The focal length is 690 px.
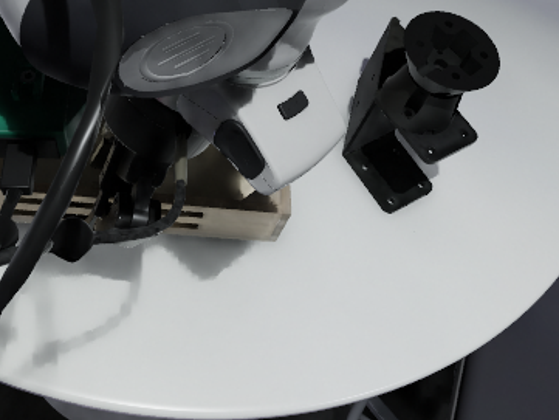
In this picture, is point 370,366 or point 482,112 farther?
point 482,112

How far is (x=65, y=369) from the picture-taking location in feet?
1.594

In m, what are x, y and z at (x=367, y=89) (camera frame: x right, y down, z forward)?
(0.076, -0.106, 0.603)

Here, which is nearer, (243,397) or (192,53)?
(192,53)

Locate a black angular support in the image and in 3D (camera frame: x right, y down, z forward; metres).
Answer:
(381,172), at (0.091, -0.034, 0.624)

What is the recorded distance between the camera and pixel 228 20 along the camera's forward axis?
0.224m

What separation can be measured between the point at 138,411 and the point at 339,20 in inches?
17.11

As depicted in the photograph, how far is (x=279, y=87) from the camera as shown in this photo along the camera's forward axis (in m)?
0.341

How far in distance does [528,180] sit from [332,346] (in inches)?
10.53

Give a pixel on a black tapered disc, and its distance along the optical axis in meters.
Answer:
(469, 70), 0.518 meters

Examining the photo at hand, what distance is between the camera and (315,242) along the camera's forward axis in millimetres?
582

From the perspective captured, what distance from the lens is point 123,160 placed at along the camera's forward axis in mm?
418

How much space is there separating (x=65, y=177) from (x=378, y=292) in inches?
18.85

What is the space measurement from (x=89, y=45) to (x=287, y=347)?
1.201ft

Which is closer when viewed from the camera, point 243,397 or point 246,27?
point 246,27

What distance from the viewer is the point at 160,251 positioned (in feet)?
1.786

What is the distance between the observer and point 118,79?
0.228 m

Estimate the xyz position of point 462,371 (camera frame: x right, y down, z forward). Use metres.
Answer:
(0.227, 0.200, 0.884)

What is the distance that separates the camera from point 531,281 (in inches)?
24.25
